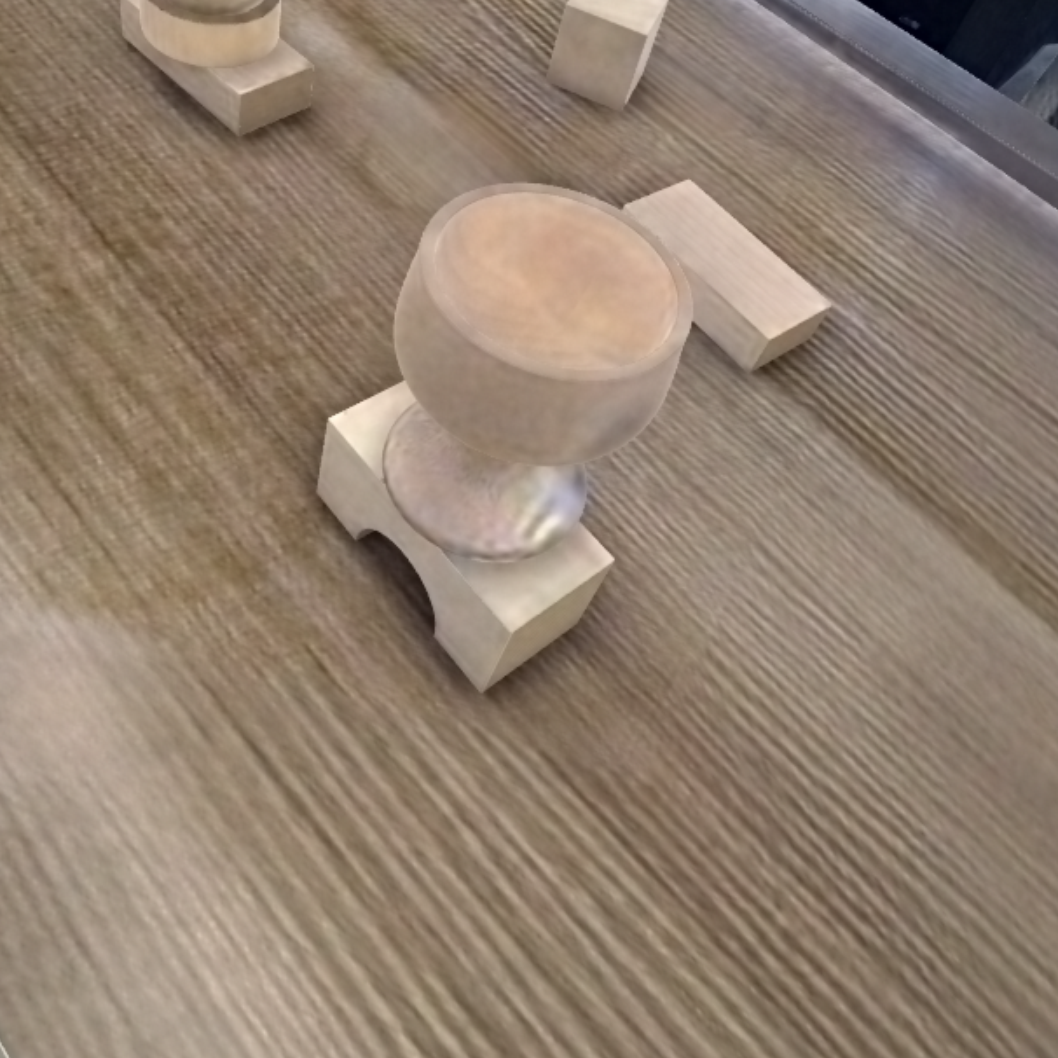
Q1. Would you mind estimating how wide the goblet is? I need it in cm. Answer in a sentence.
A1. The real-world width of the goblet is close to 4.6 cm.

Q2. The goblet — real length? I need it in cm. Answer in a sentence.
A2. Judging from the image, the goblet is about 7.2 cm long.

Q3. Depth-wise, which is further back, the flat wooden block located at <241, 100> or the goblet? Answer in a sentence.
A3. Comparing the goblet and the flat wooden block located at <241, 100>, the more distant object is the flat wooden block.

